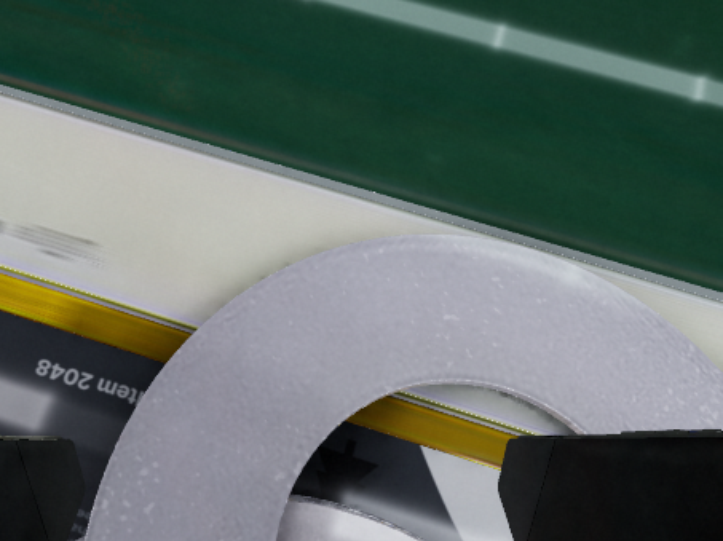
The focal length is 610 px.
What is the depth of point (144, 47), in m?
0.227
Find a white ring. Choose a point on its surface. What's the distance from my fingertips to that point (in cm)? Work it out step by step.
Where the fingertips would meet: pixel (288, 427), depth ≈ 9.7 cm
White ring: pixel (244, 425), depth ≈ 16.8 cm
Ahead = object depth - fingertip depth = 16.8 - 9.7 = 7.1 cm
Right of the fingertips ≈ -1.5 cm
Down from the fingertips ≈ 1.3 cm
Straight-line distance = √(ahead² + right² + down²) = √(7.1² + (-1.5)² + 1.3²) = 7.4 cm
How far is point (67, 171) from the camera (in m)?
0.208
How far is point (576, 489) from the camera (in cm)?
7.4
